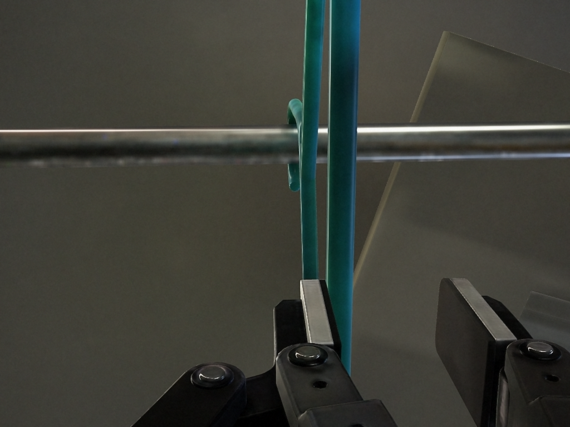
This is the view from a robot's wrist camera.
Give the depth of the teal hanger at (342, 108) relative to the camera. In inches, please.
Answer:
approx. 7.3 inches
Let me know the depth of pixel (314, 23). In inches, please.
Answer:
approx. 10.3 inches
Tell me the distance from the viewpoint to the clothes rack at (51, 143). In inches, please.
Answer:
approx. 15.1 inches
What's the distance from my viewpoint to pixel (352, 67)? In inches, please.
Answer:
approx. 7.2 inches
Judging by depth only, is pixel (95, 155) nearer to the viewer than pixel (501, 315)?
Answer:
no
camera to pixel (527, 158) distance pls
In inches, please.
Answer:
approx. 16.1 inches
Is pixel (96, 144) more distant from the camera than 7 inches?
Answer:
yes
